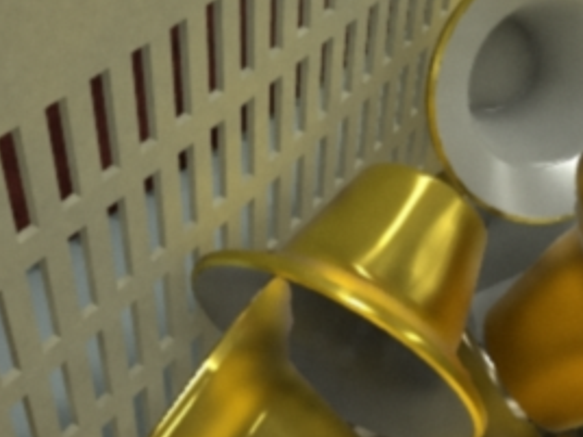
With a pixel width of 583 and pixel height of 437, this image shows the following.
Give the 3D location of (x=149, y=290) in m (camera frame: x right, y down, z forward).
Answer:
(-0.042, 0.022, 0.313)

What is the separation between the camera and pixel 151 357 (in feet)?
1.09

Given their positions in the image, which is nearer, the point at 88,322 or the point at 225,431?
the point at 225,431

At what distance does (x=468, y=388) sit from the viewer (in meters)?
0.29

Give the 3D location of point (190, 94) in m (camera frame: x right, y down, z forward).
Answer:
(-0.027, -0.034, 0.287)

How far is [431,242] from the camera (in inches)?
12.31

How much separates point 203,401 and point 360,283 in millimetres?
66

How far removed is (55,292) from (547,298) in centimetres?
14.9

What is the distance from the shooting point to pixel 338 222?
31.5 cm

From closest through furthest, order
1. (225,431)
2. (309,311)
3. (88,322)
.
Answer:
(225,431), (88,322), (309,311)

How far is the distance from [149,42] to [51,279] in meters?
0.07

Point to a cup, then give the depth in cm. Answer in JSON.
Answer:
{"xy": [547, 75], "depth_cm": 43.4}

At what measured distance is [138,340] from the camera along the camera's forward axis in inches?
12.71

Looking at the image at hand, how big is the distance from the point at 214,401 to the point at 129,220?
67 mm

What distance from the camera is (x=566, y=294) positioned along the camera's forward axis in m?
0.31

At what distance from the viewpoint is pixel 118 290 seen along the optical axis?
299mm

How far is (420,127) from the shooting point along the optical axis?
445 millimetres
